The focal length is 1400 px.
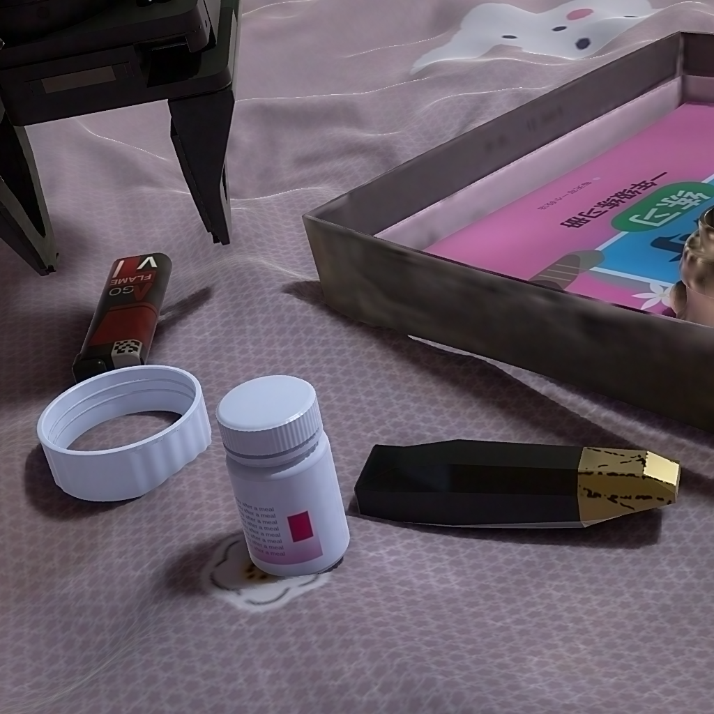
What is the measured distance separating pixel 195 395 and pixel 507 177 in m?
0.189

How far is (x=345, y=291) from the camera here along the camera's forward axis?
48.5 cm

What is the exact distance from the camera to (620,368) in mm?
404

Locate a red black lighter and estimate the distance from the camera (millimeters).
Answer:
(139, 278), 522 millimeters

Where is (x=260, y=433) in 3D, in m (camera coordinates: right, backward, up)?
(-0.023, -0.338, -0.018)

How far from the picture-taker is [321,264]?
0.487 metres

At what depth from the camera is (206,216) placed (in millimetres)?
478

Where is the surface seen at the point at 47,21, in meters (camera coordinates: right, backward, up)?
(-0.093, -0.418, 0.100)

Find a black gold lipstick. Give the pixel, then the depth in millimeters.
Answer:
(537, 496), 372 millimeters

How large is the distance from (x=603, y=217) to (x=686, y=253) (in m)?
0.103

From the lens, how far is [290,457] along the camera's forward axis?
13.50 inches

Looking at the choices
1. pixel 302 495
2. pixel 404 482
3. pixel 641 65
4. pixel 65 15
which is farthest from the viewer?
pixel 641 65

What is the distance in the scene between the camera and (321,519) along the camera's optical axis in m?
0.354

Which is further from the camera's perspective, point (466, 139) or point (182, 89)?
point (466, 139)

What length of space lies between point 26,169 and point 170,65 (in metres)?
0.088

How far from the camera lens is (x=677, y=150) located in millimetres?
566

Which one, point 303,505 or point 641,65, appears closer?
point 303,505

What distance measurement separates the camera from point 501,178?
548 mm

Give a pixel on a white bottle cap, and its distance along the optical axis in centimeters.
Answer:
[89,477], 40.3 centimeters

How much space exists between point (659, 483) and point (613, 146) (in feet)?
0.851
